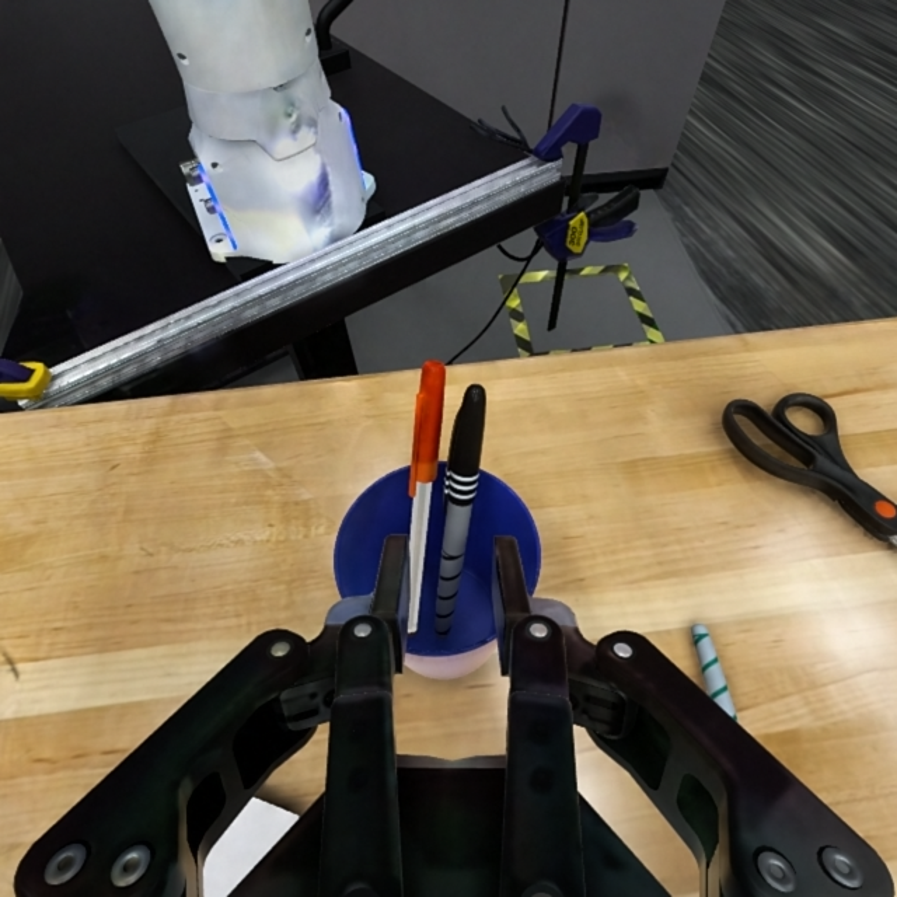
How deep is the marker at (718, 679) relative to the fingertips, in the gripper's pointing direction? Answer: 45 millimeters.
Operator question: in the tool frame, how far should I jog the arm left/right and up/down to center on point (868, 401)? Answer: Right 284 millimeters, down 21 millimeters.
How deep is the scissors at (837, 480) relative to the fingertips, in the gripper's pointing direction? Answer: 131 millimeters.
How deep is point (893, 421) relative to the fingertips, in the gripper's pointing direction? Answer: 184 millimeters.
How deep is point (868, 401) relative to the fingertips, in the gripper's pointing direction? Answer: 198 millimeters.
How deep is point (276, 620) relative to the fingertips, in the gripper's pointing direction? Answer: 79 millimeters.
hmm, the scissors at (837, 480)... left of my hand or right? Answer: Right.
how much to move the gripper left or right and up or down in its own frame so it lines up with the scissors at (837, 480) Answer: Right 226 millimeters, down 44 millimeters.
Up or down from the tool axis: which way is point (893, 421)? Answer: Down.
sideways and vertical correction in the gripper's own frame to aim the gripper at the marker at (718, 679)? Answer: Right 130 millimeters, down 107 millimeters.
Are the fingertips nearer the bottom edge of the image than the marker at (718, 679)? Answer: No.
